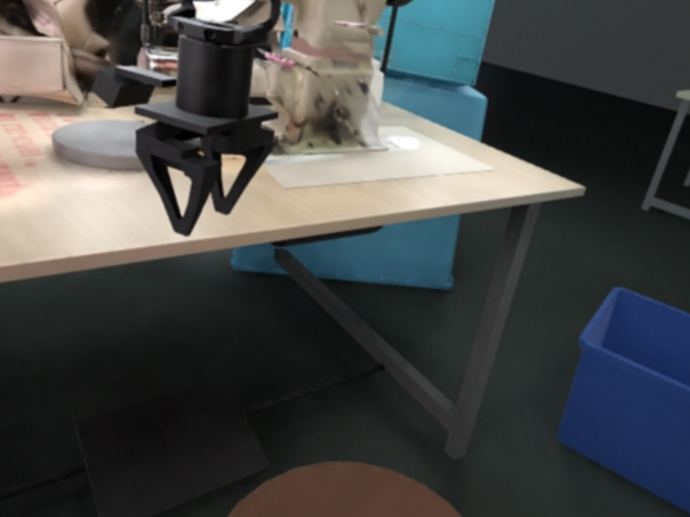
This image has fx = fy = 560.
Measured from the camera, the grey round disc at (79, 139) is 0.835 m away.
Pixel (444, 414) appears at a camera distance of 1.422 m.
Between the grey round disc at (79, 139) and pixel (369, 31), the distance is 0.518 m.
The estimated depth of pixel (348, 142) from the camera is 1.060 m.
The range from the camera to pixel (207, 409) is 1.333 m.
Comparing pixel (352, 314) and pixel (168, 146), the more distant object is pixel (352, 314).
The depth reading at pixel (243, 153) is 0.499 m.
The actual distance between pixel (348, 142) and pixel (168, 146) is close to 0.665 m.
